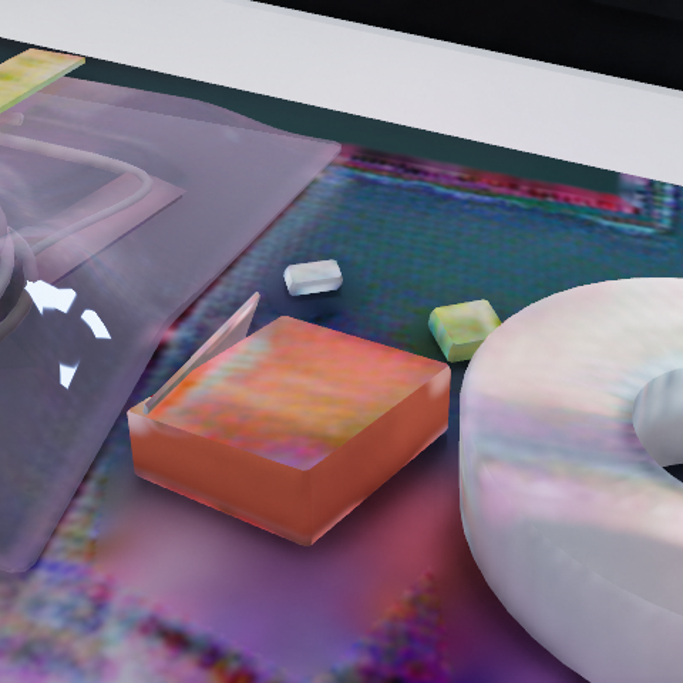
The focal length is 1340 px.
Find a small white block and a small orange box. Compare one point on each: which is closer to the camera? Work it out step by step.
Small white block: at (322, 279), depth ~ 29.1 cm
Small orange box: at (327, 409), depth ~ 23.9 cm
Comparison: 23.9 < 29.1
Closer to the camera: small orange box
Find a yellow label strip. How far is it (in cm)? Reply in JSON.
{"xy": [16, 80], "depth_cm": 33.4}
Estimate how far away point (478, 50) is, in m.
0.218
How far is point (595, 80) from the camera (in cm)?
21.5
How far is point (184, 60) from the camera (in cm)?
23.0
